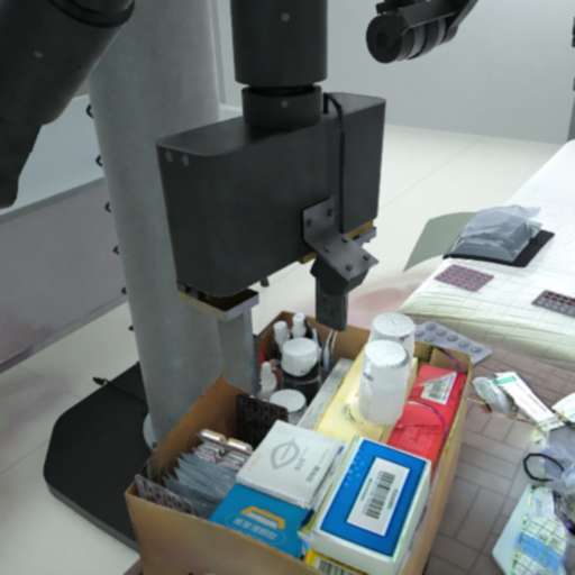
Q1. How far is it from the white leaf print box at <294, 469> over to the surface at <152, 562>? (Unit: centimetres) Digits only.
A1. 12.8

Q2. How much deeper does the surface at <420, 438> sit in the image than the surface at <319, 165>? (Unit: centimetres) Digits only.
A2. 17.4

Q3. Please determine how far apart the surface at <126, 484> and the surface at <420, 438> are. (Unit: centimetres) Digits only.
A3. 69.2

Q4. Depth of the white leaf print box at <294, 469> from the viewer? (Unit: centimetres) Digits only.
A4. 47.3

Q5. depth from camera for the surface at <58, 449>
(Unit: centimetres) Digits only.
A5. 113.0

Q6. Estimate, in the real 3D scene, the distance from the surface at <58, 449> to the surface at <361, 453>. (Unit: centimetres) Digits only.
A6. 82.8

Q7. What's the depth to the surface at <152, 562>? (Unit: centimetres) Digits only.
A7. 47.1

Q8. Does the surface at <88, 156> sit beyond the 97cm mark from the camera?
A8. yep

